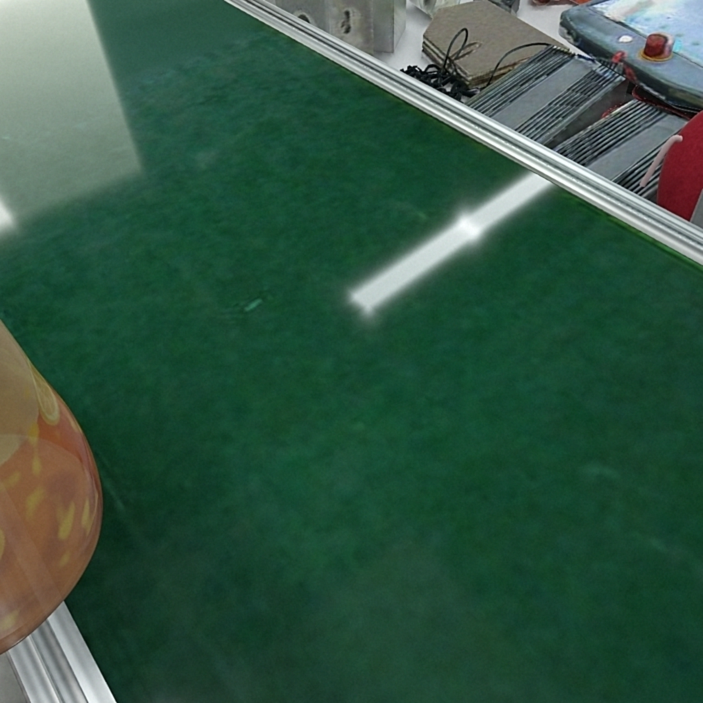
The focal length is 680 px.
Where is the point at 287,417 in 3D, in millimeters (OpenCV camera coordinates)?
(-21, 22, 231)

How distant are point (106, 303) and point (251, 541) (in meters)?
0.123

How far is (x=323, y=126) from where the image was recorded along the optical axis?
35.4 cm

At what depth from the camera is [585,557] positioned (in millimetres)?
194

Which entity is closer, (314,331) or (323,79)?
(314,331)

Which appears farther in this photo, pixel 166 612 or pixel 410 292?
pixel 410 292

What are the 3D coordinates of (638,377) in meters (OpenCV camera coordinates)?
(0.099, 0.009, 0.236)

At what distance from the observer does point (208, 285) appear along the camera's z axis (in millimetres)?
277

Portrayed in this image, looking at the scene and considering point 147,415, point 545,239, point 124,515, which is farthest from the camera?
point 545,239

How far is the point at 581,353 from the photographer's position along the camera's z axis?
0.244m

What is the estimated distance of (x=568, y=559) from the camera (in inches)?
7.61

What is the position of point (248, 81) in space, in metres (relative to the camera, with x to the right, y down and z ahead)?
(-0.059, -0.154, 0.390)

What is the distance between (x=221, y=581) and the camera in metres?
0.193

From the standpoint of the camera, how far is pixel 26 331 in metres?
0.263

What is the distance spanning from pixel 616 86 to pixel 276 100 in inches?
23.81

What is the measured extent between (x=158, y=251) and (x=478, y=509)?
0.174 meters

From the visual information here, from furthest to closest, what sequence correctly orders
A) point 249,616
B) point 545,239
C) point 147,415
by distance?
point 545,239
point 147,415
point 249,616

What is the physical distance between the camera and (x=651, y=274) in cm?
27.0

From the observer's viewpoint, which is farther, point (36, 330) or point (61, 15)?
point (61, 15)

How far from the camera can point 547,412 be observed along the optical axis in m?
0.228

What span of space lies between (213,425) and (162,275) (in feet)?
0.272

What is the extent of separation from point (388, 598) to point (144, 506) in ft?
0.261

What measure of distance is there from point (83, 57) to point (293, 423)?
315 millimetres
